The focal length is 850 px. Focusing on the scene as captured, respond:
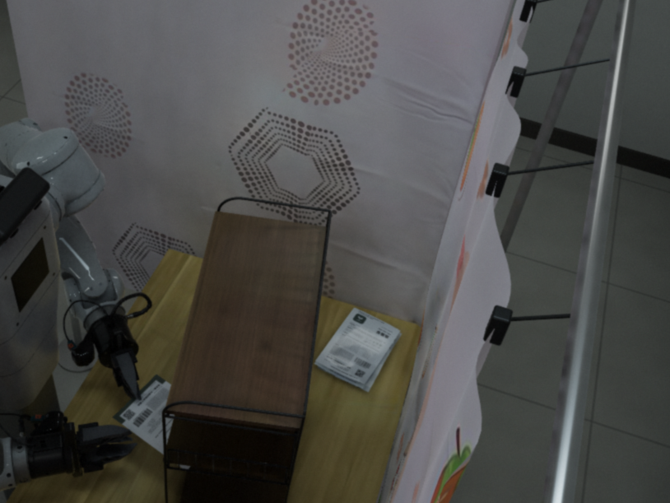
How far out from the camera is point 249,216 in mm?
1412

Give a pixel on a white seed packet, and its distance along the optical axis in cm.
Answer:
(355, 346), 177.1 cm

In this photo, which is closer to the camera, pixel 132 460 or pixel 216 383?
pixel 216 383

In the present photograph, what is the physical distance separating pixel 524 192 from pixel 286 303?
0.57 metres

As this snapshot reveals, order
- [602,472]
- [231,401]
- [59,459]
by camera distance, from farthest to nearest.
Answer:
[602,472] > [59,459] > [231,401]

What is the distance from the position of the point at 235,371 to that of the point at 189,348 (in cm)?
7.7

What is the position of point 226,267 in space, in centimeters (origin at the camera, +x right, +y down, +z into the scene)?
(-17.0, 2.6, 133.3)

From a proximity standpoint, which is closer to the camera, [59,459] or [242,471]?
[242,471]

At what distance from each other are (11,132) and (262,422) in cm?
76.3

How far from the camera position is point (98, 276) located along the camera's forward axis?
1617mm

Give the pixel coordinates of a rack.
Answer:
(245, 475)

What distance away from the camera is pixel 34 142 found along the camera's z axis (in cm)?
139.8

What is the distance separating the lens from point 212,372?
120.3 cm

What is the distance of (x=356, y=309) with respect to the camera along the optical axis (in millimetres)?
1836

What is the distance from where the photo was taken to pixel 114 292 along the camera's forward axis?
164.8cm

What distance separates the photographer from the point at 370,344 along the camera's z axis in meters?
1.78

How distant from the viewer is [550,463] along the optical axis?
51.1cm

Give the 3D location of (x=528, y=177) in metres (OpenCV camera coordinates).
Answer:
(0.362, -0.139, 1.582)

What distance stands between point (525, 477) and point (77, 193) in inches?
64.11
